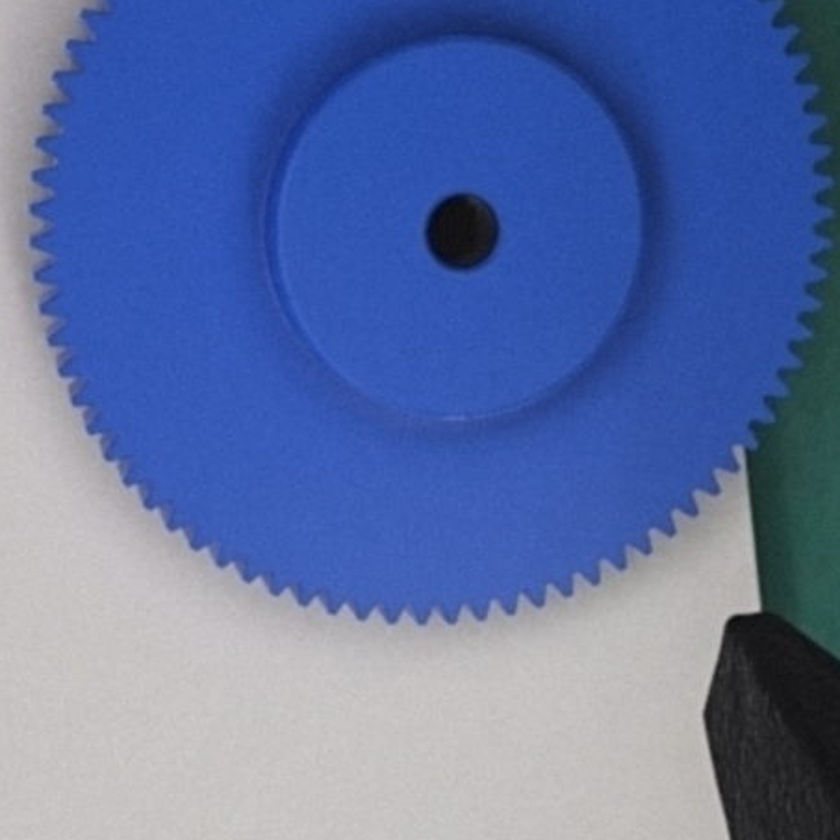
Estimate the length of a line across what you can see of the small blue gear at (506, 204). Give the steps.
True size ≈ 11.9 cm
Edges: (31, 232), (830, 185)
Size in pixels = √((830 − 31)² + (232 − 185)²) = 800 px
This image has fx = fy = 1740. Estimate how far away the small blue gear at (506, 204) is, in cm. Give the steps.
Distance = focal length × true size / size in pixels = 1740 × 11.9 / 800 = 25.9 cm
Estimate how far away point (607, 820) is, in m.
0.29
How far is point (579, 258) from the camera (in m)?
0.25
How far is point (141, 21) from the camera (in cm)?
24.1
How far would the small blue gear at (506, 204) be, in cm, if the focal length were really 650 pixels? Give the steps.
Distance = focal length × true size / size in pixels = 650 × 11.9 / 800 = 9.7 cm
